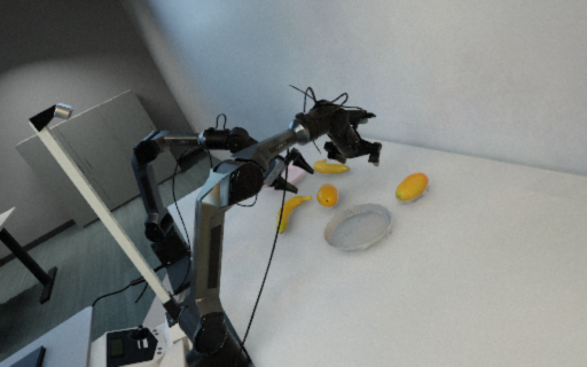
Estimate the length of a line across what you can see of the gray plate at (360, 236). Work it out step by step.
Actual size: about 18.1 cm
Opposite edges: (328, 243), (390, 212)
Apparent size = sqrt((390 - 328)^2 + (243 - 212)^2) = 69 px
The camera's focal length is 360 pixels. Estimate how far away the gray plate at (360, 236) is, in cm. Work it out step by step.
Depth = focal length * actual size / apparent size = 360 * 18.1 / 69 = 94.4 cm
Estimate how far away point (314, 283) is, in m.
0.849
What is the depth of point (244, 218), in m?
1.281
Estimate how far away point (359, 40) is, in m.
1.174
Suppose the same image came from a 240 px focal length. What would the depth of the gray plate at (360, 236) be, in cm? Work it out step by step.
Depth = focal length * actual size / apparent size = 240 * 18.1 / 69 = 63.0 cm
